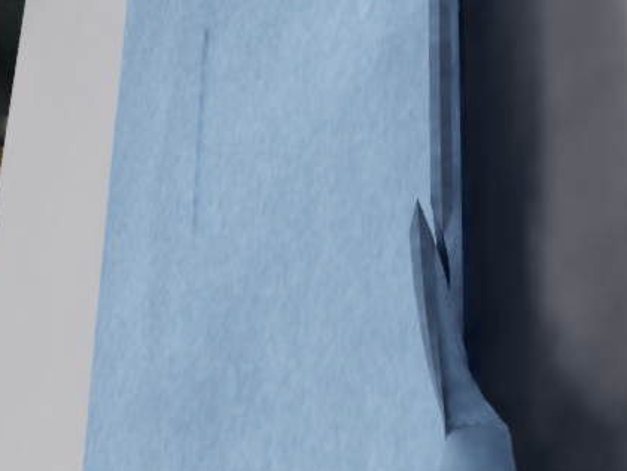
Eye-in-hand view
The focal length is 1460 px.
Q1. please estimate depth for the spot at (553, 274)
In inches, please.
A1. approx. 11.9 inches

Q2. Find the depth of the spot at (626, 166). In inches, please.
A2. approx. 11.3 inches

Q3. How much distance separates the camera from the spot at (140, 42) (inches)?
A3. approx. 21.9 inches

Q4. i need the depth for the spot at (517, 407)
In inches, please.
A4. approx. 12.0 inches

